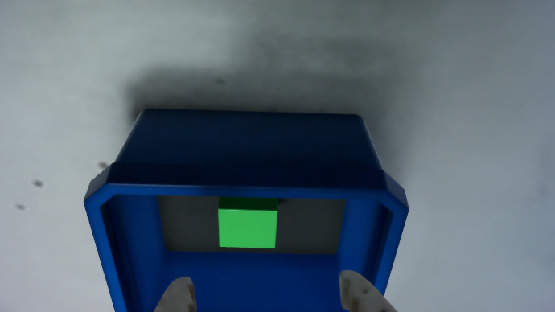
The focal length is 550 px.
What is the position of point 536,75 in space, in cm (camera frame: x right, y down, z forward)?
(10.4, -3.2, 22.1)

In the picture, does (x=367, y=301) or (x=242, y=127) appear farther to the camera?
(x=242, y=127)

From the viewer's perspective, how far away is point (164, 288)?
0.276 m

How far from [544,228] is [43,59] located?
0.821ft

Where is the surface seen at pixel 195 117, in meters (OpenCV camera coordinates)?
(-0.034, -0.016, 0.226)

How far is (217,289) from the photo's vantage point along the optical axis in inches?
10.89

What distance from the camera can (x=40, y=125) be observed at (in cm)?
23.8

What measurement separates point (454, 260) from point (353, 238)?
81 mm

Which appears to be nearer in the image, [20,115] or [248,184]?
[248,184]

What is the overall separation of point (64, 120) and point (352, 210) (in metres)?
0.132

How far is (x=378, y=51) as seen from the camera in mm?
214

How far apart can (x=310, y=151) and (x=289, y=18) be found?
5.0cm

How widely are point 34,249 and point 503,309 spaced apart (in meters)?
0.272

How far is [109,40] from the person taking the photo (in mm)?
211

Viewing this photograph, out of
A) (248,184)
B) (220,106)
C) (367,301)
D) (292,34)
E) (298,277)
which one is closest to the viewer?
(367,301)

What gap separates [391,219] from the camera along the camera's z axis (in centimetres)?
19.7

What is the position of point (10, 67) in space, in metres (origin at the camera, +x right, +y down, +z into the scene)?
(-0.105, -0.035, 0.219)

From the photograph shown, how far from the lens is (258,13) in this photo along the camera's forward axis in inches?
8.00

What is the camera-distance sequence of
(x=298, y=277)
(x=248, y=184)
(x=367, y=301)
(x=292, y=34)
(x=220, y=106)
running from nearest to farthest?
(x=367, y=301)
(x=248, y=184)
(x=292, y=34)
(x=220, y=106)
(x=298, y=277)

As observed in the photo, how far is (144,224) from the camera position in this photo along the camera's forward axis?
246mm

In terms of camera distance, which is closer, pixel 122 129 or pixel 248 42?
pixel 248 42

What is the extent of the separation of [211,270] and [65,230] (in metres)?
0.077

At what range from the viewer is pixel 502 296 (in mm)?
324
